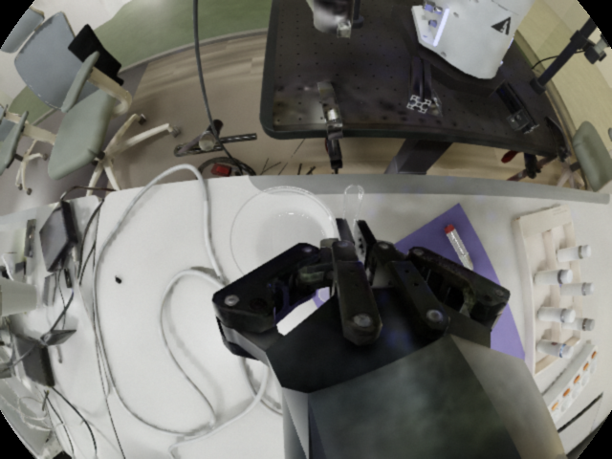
the clear utensil at pixel (x=351, y=213) / the screwdriver at pixel (x=454, y=239) distance ... 225mm.
the drink cup at pixel (x=37, y=299) depth ... 317mm.
the clear utensil at pixel (x=351, y=213) or the spot at pixel (x=212, y=39) in front ... The clear utensil at pixel (x=351, y=213).
the spot at pixel (x=252, y=315) → the drink cup at pixel (x=37, y=299) length ... 694mm.
